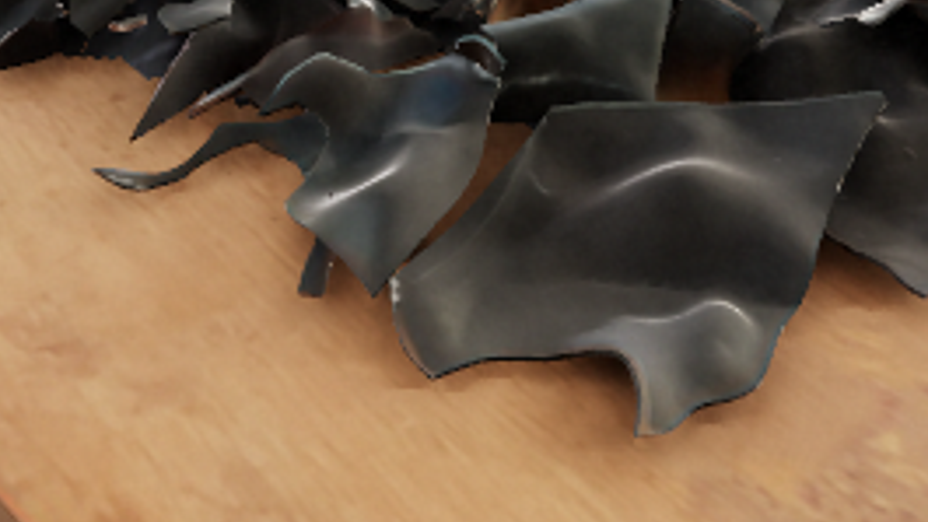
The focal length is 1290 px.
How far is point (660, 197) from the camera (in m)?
0.278
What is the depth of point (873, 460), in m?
0.239
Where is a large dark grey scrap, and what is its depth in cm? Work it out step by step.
Location: (590, 215)
Opposite edges: (392, 277), (815, 262)
Size in the image = √((815 − 392)² + (277 − 262)²) = 423 px
True size ≈ 8.9 cm
Depth = focal length × true size ÷ size in the image = 1290 × 8.9 ÷ 423 = 27.1 cm
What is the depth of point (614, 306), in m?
0.271
